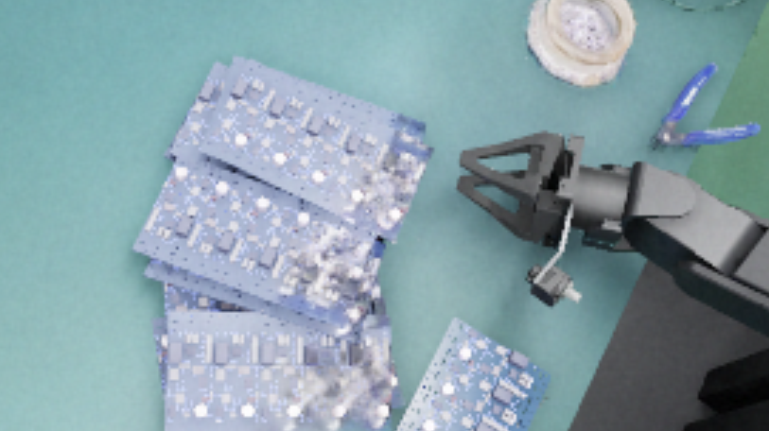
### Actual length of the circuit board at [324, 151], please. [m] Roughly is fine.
Physically, the circuit board at [324, 151] is about 0.19m in length.

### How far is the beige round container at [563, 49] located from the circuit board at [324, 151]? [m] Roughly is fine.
Straight-line distance, the beige round container at [563, 49] to the circuit board at [324, 151]: 0.28m.

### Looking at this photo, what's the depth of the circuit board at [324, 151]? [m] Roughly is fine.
Judging by eye, the circuit board at [324, 151] is 0.90m from the camera.

